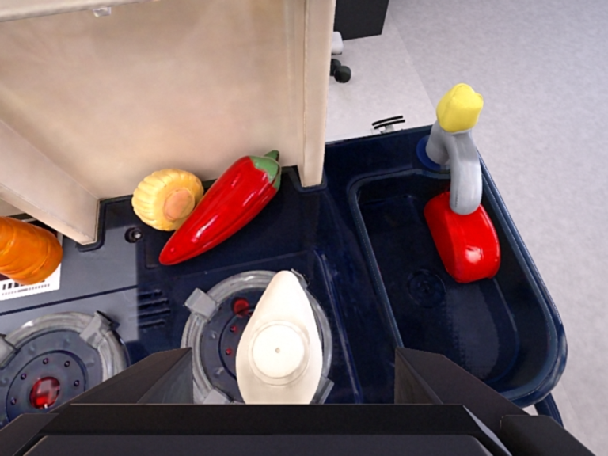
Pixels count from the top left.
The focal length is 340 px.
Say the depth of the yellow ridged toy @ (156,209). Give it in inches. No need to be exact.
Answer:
about 7 inches
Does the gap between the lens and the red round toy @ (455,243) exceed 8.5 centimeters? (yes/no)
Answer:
yes
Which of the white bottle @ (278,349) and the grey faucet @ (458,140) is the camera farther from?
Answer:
the grey faucet
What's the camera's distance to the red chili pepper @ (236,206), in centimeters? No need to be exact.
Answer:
about 19 centimeters
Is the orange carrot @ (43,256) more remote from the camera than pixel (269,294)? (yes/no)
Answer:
yes
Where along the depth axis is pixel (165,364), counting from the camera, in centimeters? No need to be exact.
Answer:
about 8 centimeters
